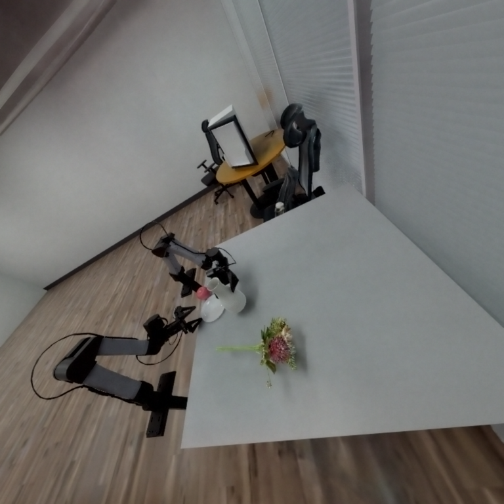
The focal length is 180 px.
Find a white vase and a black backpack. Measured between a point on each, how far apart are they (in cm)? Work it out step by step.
White vase: at (233, 301), depth: about 76.0 cm
Black backpack: at (294, 201), depth: about 138.5 cm
Gap in the image plane: about 72.3 cm
Depth gap = 138.5 - 76.0 = 62.5 cm
Straight-line distance = sqrt(gap in the image plane^2 + depth gap^2) = sqrt(72.3^2 + 62.5^2) = 95.6 cm
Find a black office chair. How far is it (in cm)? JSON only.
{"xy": [312, 163], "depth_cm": 105.4}
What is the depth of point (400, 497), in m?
0.775
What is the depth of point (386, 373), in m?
0.495
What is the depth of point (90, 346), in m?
0.571
